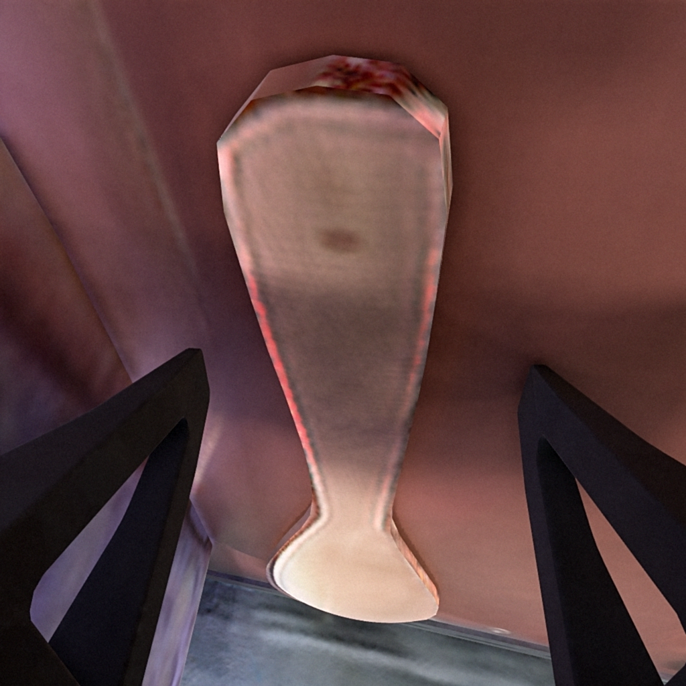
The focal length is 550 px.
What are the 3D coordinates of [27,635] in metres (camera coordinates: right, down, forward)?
(-0.035, 0.033, 0.062)

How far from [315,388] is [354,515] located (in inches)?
3.01

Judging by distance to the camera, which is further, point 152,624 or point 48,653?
point 152,624

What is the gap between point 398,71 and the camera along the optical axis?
6.6 centimetres

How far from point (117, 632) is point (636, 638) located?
0.085 meters

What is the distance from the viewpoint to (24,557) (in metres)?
0.060

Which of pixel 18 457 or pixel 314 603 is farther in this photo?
pixel 314 603

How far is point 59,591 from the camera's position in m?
0.128

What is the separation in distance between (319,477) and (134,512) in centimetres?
6.9

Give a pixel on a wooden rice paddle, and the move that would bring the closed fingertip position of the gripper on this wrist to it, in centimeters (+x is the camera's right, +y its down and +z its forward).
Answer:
(321, 227), offset (-0.8, -2.4, -3.8)

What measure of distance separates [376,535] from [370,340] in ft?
0.373

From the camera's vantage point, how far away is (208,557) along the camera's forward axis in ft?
0.923

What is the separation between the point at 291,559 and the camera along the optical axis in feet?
0.787

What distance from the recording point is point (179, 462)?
0.345ft

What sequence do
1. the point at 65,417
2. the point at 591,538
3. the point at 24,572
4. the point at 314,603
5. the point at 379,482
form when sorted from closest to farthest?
the point at 24,572 < the point at 591,538 < the point at 65,417 < the point at 379,482 < the point at 314,603

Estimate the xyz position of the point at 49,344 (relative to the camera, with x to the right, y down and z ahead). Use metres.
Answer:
(-0.059, 0.000, 0.112)

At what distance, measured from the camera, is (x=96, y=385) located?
13.5cm

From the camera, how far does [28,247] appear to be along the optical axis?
102 mm
